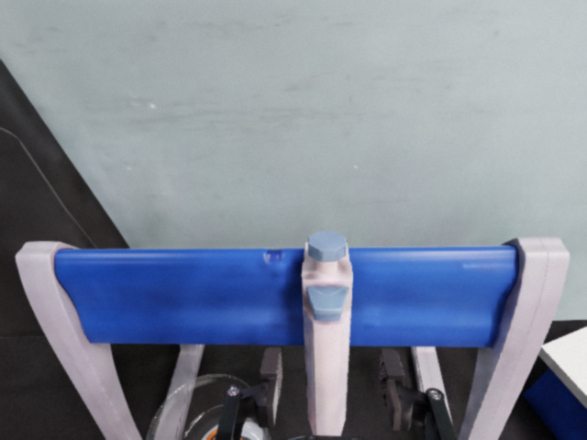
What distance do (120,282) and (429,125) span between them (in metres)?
0.52

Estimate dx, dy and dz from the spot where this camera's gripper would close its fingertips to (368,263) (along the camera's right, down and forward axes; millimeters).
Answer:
(22, -51, 13)

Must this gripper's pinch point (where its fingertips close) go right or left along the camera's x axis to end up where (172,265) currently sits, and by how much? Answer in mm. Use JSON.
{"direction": "left", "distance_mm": 87}

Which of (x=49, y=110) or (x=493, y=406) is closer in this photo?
(x=493, y=406)

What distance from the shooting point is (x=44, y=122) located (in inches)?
21.98

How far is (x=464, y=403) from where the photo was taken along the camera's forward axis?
377 millimetres

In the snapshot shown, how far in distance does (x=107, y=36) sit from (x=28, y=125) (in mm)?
197

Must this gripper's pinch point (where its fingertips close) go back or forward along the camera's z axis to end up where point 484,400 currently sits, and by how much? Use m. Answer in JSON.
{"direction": "forward", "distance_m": 0.051}

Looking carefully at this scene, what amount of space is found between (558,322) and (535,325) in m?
0.33

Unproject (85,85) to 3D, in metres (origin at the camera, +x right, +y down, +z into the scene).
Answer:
(-0.308, -0.199, 0.517)

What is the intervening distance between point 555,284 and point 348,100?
0.42m

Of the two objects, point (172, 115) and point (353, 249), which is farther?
point (172, 115)

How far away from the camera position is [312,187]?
657mm

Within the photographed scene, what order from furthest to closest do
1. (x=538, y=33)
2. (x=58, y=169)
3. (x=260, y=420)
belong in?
(x=58, y=169)
(x=538, y=33)
(x=260, y=420)

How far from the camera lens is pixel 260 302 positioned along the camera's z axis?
0.683 feet

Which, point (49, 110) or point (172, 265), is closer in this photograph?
point (172, 265)

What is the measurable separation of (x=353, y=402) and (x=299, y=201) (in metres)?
0.38

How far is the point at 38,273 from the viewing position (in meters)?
0.20

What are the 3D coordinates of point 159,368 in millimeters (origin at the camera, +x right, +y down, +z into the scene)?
(-165, 182, 429)

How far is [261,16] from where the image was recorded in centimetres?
45.4

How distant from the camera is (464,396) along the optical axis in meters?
0.38

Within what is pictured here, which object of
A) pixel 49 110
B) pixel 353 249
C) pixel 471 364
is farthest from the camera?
pixel 49 110

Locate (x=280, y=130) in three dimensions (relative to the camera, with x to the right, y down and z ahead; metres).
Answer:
(-0.022, -0.147, 0.572)

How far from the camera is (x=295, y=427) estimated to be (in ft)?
1.22

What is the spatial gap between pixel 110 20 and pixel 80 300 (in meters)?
0.41

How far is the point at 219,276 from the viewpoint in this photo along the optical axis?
19.7 centimetres

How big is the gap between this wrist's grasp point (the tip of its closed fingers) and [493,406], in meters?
0.13
